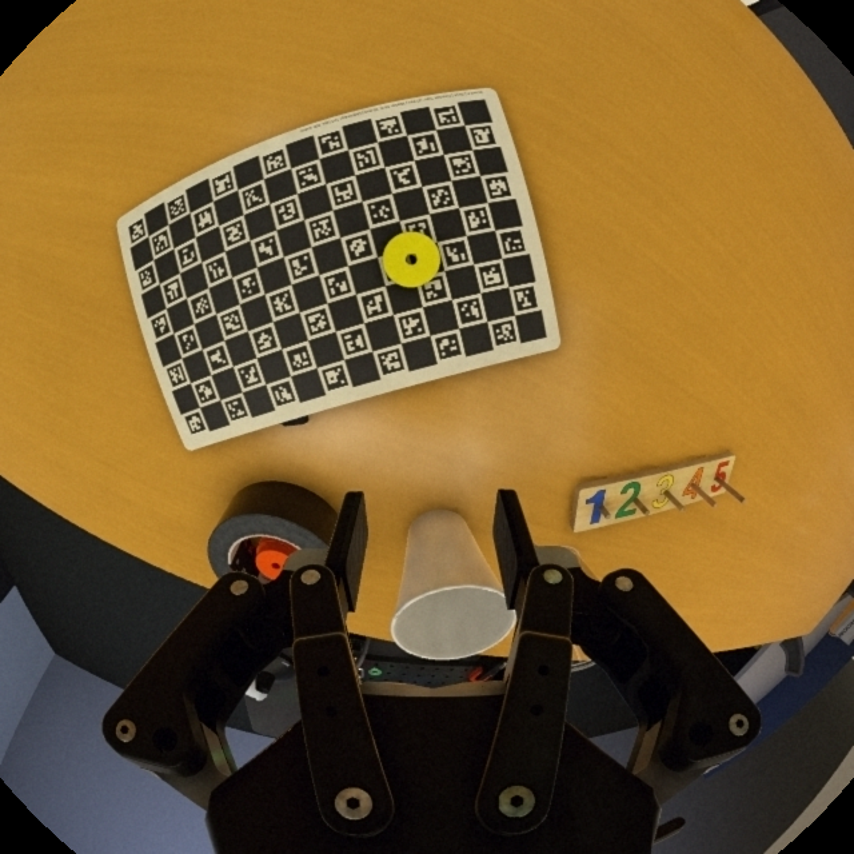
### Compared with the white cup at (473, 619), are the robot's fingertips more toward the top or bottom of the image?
top

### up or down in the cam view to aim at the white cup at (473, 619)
down

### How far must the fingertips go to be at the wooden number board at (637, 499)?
around 0.282 meters

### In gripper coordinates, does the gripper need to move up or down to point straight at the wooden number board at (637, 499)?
down

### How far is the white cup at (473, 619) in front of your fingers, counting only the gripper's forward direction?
around 0.074 meters

